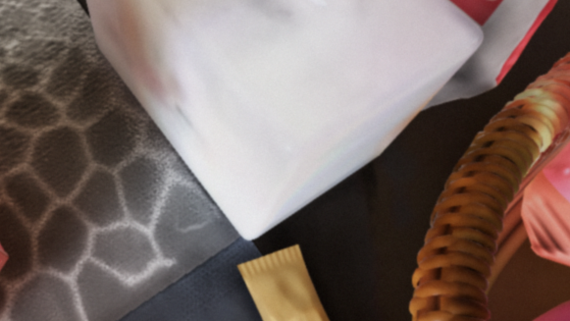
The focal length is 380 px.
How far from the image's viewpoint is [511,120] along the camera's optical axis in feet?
0.569

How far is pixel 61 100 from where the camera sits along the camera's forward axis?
0.212m

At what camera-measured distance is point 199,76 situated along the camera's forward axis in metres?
0.141

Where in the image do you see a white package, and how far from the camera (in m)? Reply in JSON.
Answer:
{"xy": [258, 53], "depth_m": 0.135}

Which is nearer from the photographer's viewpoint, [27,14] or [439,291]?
[439,291]

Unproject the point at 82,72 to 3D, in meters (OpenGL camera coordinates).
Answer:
(-0.130, 0.056, -0.226)

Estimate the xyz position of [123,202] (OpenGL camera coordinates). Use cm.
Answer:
(-8.9, -2.3, -19.1)

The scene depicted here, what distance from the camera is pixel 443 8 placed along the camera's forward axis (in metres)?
0.171

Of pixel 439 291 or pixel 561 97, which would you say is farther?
pixel 561 97

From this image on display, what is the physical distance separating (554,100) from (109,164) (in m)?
0.209

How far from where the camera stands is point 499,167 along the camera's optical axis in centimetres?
15.6

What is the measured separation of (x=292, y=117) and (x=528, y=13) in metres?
0.103

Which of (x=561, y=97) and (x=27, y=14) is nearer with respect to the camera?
(x=561, y=97)

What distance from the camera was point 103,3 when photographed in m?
0.184

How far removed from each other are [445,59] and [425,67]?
1.2cm

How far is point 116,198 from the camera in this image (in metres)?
0.191

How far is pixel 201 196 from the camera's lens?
0.671 ft

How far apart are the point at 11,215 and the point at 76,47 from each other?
12.1cm
